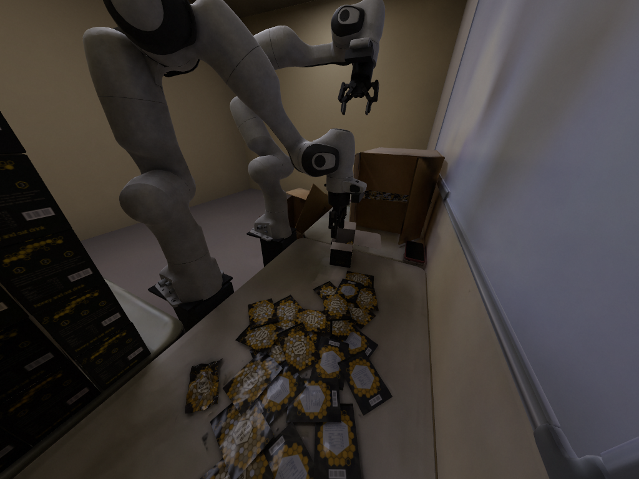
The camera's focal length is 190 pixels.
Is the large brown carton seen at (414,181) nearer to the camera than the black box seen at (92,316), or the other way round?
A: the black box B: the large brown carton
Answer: A
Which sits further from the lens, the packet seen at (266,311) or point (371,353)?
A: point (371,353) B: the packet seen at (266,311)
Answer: B
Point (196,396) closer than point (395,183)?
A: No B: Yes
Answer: B
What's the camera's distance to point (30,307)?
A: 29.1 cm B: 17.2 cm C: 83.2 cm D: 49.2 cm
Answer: A
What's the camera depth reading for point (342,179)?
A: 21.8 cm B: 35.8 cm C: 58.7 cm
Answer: C
